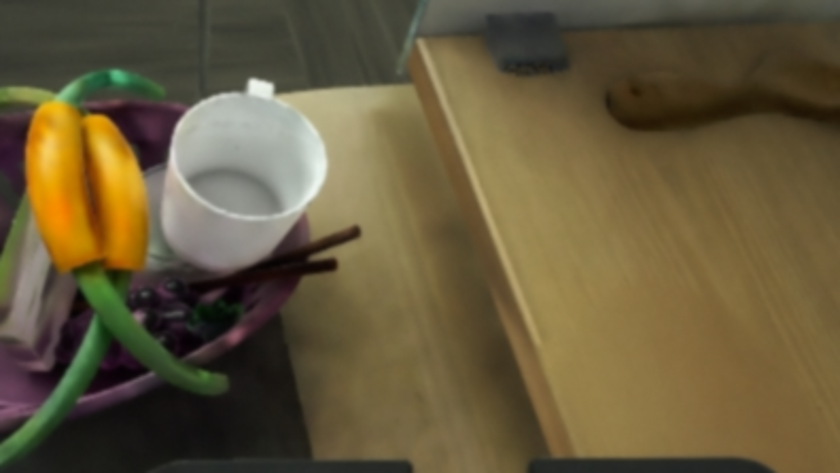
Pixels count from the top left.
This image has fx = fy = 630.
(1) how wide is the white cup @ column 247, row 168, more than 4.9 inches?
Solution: no
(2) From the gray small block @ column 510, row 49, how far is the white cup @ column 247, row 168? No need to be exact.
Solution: It's about 7 inches.
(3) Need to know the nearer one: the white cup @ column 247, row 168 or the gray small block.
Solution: That would be the white cup.
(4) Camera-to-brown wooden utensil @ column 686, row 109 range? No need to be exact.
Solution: It's roughly 19 inches from the lens.
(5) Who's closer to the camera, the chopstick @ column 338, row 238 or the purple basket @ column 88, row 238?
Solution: It looks like the purple basket is nearer.
